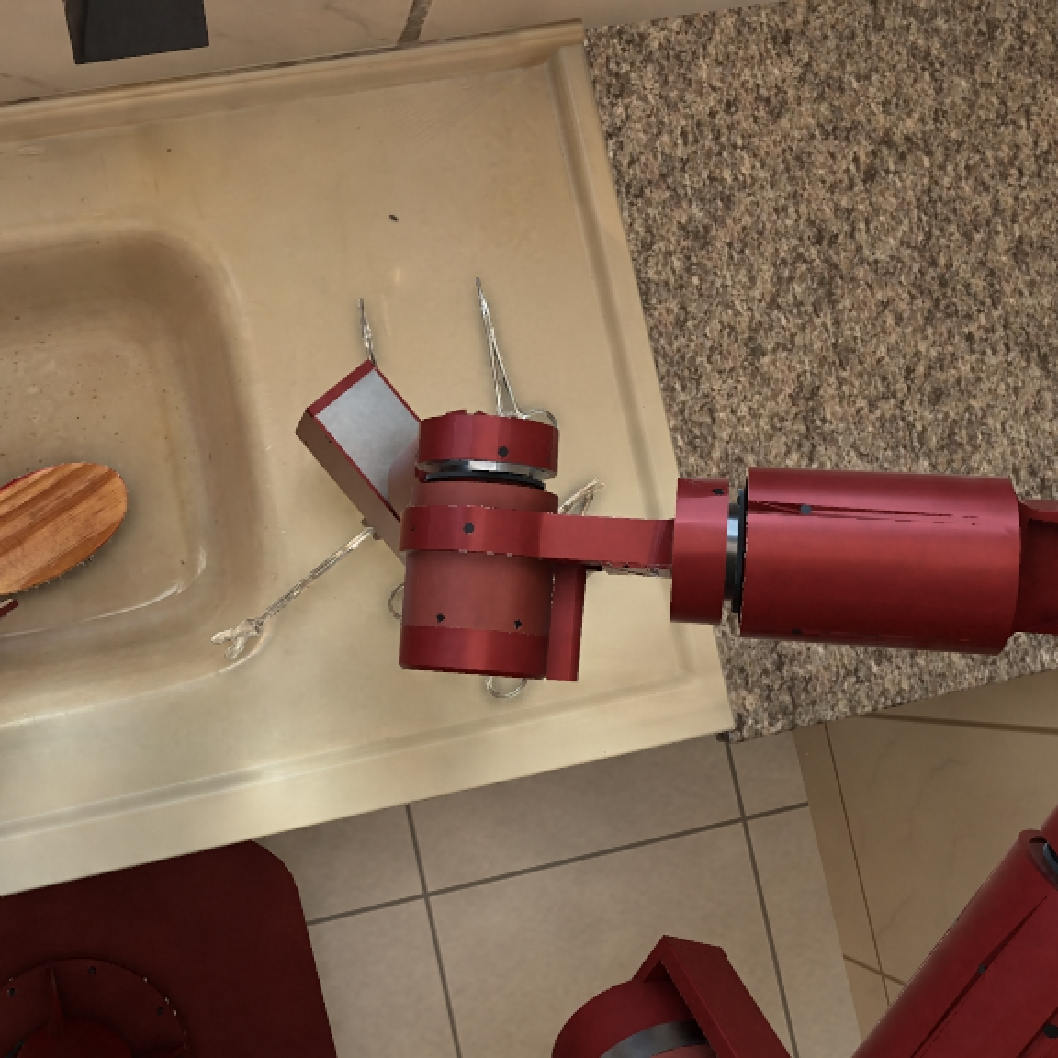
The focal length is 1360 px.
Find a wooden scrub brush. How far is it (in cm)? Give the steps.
Pixel: (54, 528)
Edge pixels: (9, 482), (68, 571)
Apparent span = √((68 − 9)² + (571 − 482)²) = 107 px
Physical span ≈ 7.5 cm
Depth = focal length × physical span / apparent span = 1360 × 7.5 / 107 = 95.3 cm
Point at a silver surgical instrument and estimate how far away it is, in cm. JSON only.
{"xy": [237, 645], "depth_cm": 82.4}
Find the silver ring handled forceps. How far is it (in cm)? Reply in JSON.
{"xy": [526, 414], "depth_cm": 93.2}
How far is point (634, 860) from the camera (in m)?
1.817
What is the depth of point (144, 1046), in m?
1.476
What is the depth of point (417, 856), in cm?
178.0
